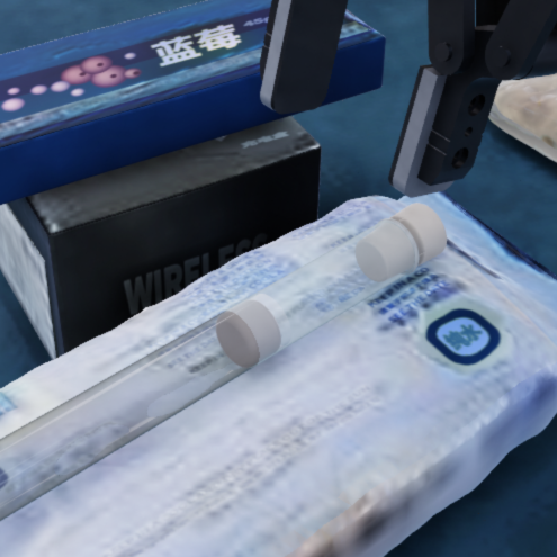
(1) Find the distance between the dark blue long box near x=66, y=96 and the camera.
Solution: It's about 480 mm away.
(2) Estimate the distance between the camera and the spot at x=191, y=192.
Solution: It's about 477 mm away.
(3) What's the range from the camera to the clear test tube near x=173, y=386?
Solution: It's roughly 408 mm from the lens.
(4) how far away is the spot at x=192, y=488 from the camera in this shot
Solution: Close to 399 mm.
